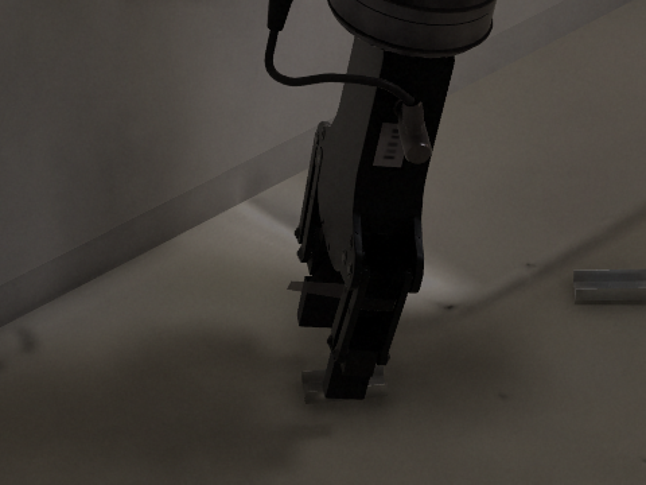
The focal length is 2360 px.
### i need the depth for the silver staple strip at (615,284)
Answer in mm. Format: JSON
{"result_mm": 952}

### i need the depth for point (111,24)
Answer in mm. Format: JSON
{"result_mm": 908}

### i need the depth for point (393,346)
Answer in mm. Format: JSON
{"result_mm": 927}

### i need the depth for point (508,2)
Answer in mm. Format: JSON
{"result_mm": 1062}

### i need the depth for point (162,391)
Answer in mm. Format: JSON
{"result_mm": 910}

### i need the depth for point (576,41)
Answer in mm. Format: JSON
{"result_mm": 1097}

